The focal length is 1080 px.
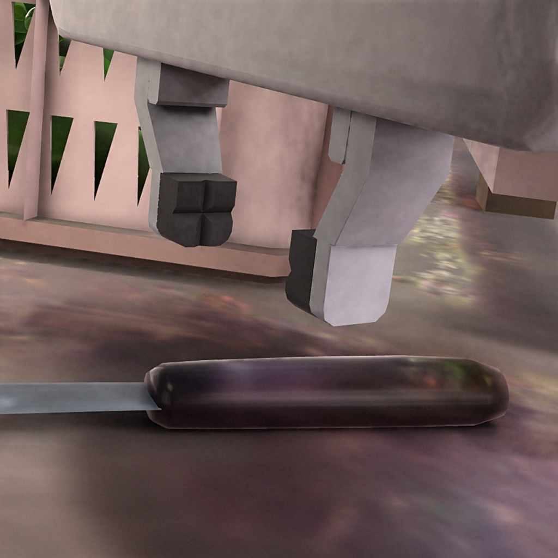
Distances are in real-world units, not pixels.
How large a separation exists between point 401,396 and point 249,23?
4.07 inches

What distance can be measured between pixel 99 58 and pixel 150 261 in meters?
0.08

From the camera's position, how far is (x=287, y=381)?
0.876 feet

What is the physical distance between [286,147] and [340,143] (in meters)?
0.17

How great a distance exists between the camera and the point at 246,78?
0.757 ft

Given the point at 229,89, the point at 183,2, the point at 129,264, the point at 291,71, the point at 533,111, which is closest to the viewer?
the point at 533,111

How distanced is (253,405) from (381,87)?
9.8cm

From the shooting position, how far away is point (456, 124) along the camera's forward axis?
0.584 feet

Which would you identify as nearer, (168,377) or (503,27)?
(503,27)

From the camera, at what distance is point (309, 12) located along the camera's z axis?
0.21 m

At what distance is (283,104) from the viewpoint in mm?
381

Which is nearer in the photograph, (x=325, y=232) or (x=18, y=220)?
(x=325, y=232)

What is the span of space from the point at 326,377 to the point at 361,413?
0.01 metres

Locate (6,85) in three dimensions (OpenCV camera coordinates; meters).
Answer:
(-0.098, -0.070, 0.391)

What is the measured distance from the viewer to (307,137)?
387 mm

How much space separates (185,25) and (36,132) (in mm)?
156

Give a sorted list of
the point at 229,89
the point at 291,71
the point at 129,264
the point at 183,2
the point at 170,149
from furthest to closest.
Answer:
the point at 129,264, the point at 229,89, the point at 170,149, the point at 183,2, the point at 291,71

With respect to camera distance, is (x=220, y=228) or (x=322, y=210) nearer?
(x=220, y=228)

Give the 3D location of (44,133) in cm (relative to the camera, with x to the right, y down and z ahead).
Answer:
(-8.5, -5.3, 39.3)

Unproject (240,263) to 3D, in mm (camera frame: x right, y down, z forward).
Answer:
(-14, -6, 387)

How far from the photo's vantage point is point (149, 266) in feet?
1.33

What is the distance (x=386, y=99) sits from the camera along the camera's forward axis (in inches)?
7.55

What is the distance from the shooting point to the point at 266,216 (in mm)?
392
